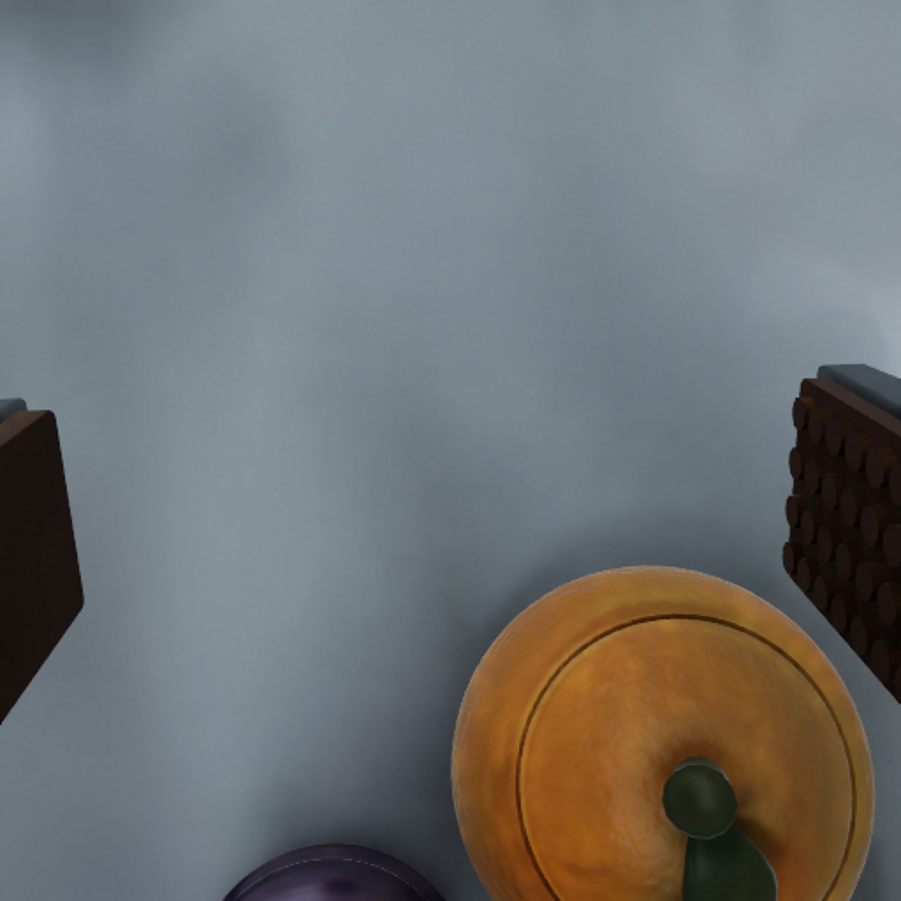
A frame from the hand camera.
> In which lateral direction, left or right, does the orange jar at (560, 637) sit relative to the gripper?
right
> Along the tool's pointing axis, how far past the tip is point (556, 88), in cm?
23.6 cm
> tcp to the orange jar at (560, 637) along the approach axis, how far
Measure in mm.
103 mm
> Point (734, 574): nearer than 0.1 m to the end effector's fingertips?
no
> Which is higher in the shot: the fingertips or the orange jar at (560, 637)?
the fingertips
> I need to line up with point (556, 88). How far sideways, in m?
0.045 m to the right
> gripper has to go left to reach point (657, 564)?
no
